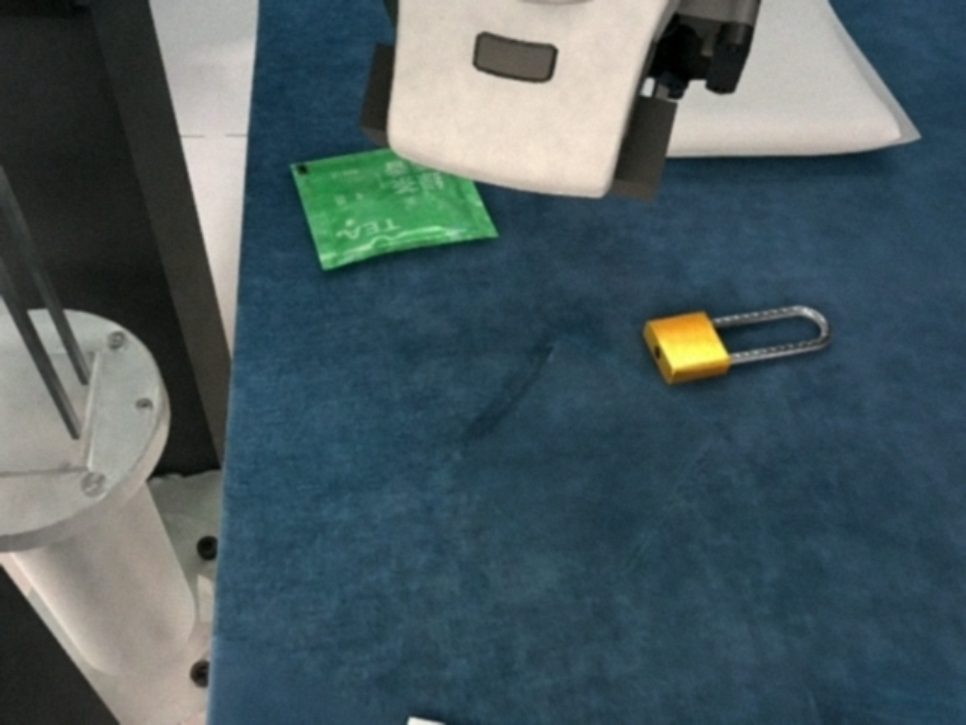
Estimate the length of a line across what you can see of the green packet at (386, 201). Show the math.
True size ≈ 9.7 cm
Edges: (307, 217), (473, 185)
Apparent size = √((473 - 307)² + (217 - 185)²) = 169 px
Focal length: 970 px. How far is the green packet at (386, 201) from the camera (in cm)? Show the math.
Depth = focal length × true size / apparent size = 970 × 9.7 / 169 = 55.7 cm
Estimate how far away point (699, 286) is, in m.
0.530
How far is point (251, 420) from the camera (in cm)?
45.8
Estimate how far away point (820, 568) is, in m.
0.431
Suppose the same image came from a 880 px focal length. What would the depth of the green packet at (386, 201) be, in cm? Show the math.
Depth = focal length × true size / apparent size = 880 × 9.7 / 169 = 50.5 cm
